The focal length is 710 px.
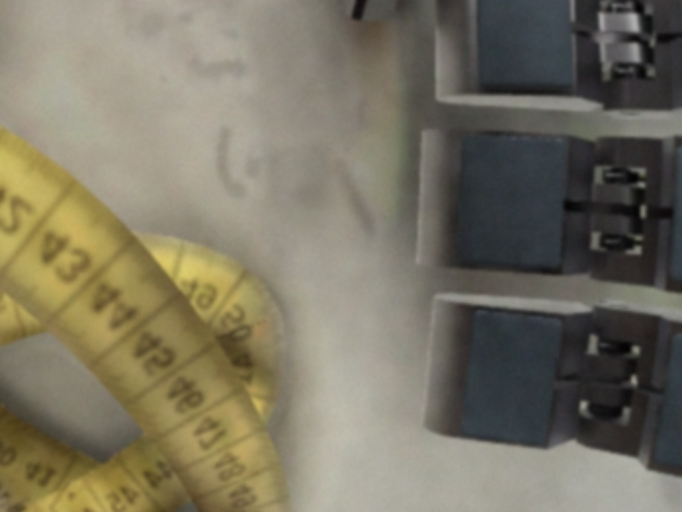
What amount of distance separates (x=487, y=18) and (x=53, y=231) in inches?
3.01

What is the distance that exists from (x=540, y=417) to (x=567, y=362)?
1.1cm

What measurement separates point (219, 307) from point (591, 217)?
0.07 metres

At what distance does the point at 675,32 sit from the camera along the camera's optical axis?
0.11 metres

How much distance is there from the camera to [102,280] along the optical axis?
0.09m

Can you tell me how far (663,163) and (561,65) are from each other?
0.98 inches

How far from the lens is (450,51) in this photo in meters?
0.12

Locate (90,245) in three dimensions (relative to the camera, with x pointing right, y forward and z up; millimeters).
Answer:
(-32, 87, 2)

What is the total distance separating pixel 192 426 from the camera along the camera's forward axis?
107 millimetres

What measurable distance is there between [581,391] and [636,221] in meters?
0.03

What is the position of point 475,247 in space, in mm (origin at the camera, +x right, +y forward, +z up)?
(23, 120, 2)

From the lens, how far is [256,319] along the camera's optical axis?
0.13 m

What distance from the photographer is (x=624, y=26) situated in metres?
0.12

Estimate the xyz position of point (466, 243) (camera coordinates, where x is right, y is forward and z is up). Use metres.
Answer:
(0.021, 0.120, 0.002)

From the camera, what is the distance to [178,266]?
0.415 ft

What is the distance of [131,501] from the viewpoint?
0.448ft

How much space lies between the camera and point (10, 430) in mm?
132
